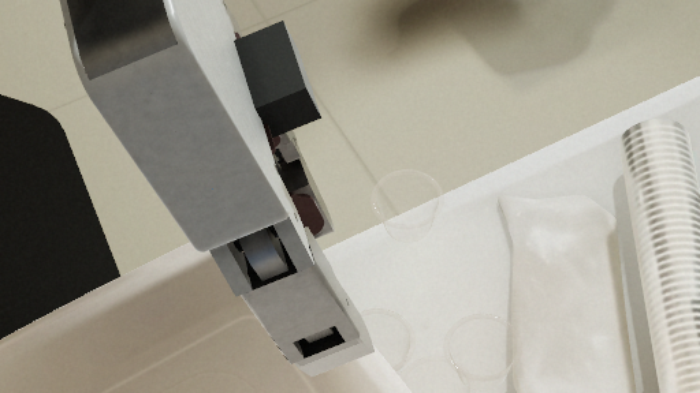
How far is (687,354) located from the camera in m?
0.955

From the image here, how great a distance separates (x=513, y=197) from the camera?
1075 millimetres

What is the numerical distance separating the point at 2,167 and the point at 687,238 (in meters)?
0.919

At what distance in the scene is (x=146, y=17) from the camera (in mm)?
577

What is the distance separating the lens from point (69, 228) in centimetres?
167.7

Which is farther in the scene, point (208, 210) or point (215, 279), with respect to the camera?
point (215, 279)

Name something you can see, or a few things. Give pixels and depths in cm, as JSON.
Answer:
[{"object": "clear cup", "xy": [465, 343], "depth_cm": 100.5}]

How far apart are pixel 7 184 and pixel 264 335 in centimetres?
75.6

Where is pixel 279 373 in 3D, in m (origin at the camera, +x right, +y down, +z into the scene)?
(-0.042, 0.106, 1.008)

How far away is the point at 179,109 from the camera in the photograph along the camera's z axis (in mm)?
595

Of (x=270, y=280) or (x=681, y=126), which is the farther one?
(x=681, y=126)

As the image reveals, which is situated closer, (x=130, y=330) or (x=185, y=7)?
(x=185, y=7)

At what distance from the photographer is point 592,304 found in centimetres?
101.1

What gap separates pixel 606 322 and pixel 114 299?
0.293 m

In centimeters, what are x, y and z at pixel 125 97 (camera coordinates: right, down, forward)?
(-7.8, -3.4, 58.2)

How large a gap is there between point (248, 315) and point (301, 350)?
0.264 meters

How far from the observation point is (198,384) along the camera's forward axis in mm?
1006

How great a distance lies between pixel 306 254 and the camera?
2.279 feet
